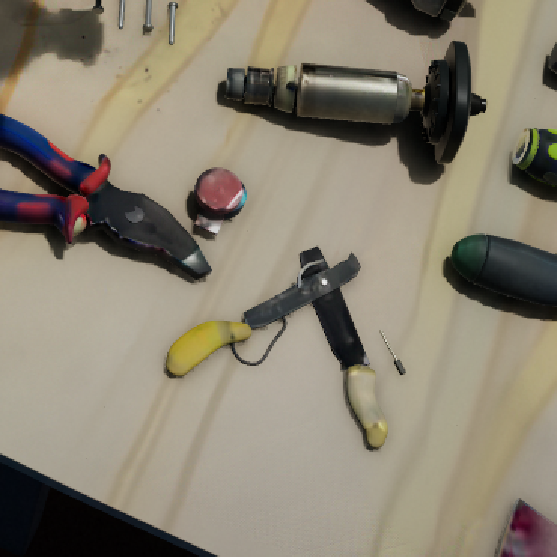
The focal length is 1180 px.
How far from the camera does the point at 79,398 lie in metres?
0.670

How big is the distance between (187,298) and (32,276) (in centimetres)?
9.2

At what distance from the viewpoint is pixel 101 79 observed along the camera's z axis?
75.3 cm

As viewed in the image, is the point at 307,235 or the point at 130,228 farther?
the point at 307,235

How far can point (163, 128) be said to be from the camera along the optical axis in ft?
2.460

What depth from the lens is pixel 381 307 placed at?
2.420ft

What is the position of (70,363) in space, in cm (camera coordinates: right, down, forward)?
(-11.9, 4.9, 67.7)

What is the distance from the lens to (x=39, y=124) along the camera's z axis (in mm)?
731

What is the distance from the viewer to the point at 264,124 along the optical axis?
0.769 meters

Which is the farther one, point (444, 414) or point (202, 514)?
point (444, 414)

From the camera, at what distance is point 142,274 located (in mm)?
708

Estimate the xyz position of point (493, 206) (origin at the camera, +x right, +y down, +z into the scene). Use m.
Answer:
(0.143, -0.048, 0.786)

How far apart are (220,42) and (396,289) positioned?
204mm

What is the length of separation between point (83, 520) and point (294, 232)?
1.691 feet

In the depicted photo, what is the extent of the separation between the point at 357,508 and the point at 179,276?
172 mm

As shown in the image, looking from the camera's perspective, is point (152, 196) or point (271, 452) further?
point (152, 196)

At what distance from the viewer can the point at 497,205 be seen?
0.788 metres

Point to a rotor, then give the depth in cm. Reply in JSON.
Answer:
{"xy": [363, 97], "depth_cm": 75.1}
